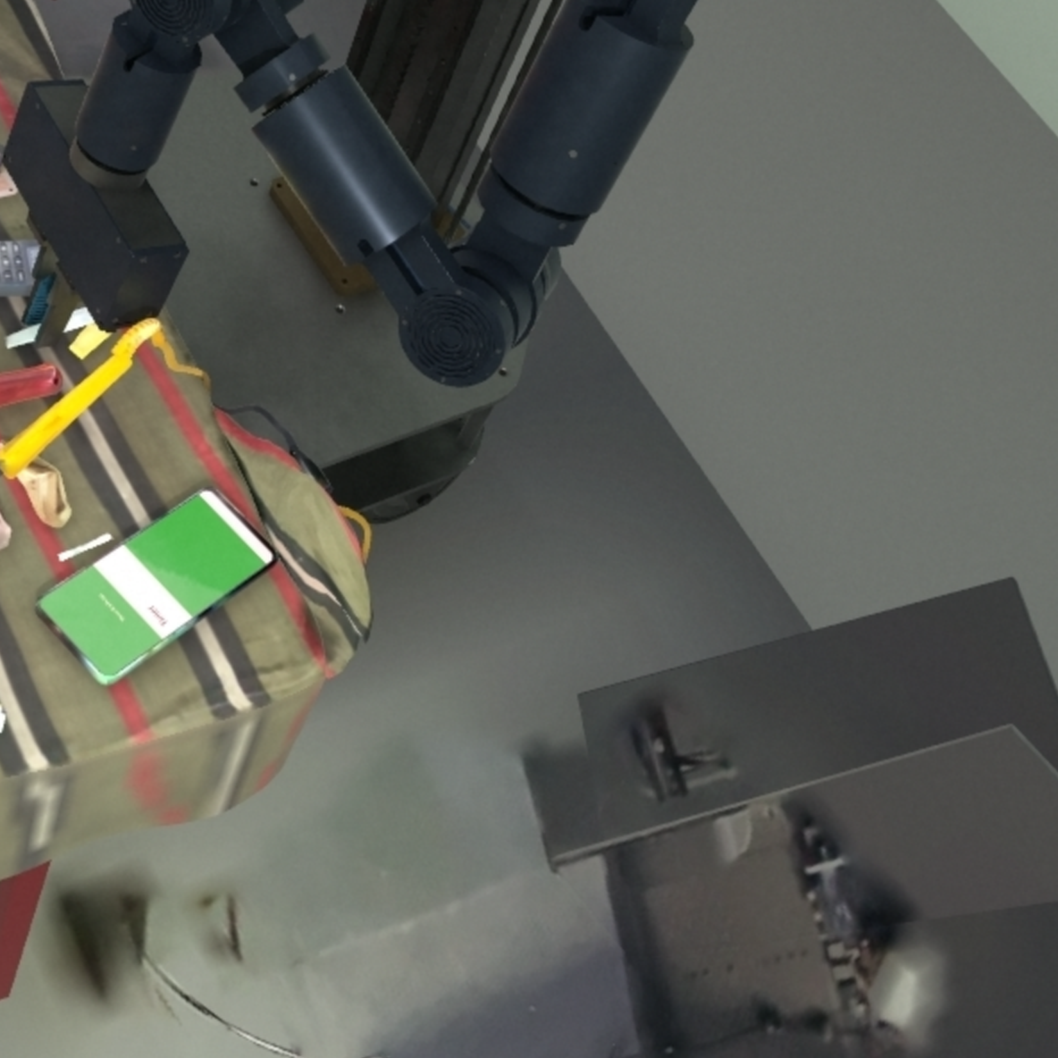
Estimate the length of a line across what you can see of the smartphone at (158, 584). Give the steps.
Real span ≈ 7.7 cm
Edge pixels: (126, 540), (190, 628)
Apparent span = √((190 - 126)² + (628 - 540)²) = 109 px
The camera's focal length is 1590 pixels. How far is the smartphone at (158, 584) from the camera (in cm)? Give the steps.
Depth = focal length × real span / apparent span = 1590 × 7.7 / 109 = 112.3 cm
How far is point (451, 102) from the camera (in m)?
1.591
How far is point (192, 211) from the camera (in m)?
1.764
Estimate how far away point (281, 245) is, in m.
1.777
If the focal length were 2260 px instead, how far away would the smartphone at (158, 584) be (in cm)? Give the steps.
Depth = focal length × real span / apparent span = 2260 × 7.7 / 109 = 159.7 cm
